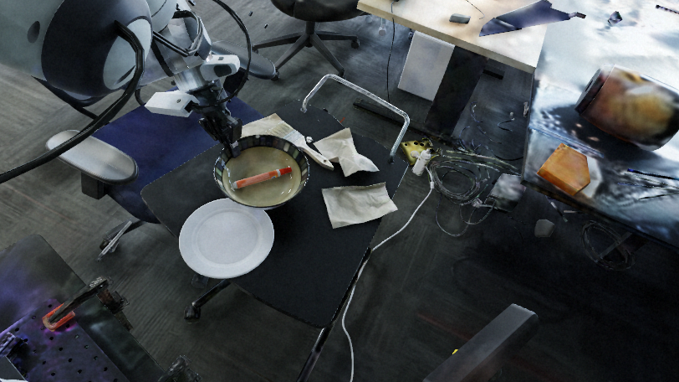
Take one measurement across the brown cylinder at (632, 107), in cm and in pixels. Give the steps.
Real size ≈ 23.2 cm
Edges: (617, 138), (649, 76)
Apparent size = √((649 − 617)² + (138 − 76)²) = 70 px
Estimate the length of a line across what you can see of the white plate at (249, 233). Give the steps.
Real size ≈ 18.8 cm
Edges: (183, 225), (267, 254)
Apparent size = √((267 − 183)² + (254 − 225)²) = 89 px
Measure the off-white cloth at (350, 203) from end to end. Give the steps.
Real size ≈ 15.6 cm
Edges: (326, 208), (388, 196)
Apparent size = √((388 − 326)² + (208 − 196)²) = 63 px
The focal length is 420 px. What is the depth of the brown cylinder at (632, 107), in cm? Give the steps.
Depth = focal length × real size / apparent size = 420 × 23.2 / 70 = 139.2 cm
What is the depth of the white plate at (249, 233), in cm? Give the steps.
Depth = focal length × real size / apparent size = 420 × 18.8 / 89 = 88.7 cm
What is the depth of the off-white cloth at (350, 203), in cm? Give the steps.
Depth = focal length × real size / apparent size = 420 × 15.6 / 63 = 104.0 cm
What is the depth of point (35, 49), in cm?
32.0
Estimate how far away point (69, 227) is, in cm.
159.8
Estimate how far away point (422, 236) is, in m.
1.841
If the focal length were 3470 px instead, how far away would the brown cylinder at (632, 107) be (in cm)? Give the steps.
Depth = focal length × real size / apparent size = 3470 × 23.2 / 70 = 1150.1 cm
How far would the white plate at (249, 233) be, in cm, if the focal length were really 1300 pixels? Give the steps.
Depth = focal length × real size / apparent size = 1300 × 18.8 / 89 = 274.6 cm
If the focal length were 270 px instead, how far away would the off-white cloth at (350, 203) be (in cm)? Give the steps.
Depth = focal length × real size / apparent size = 270 × 15.6 / 63 = 66.9 cm
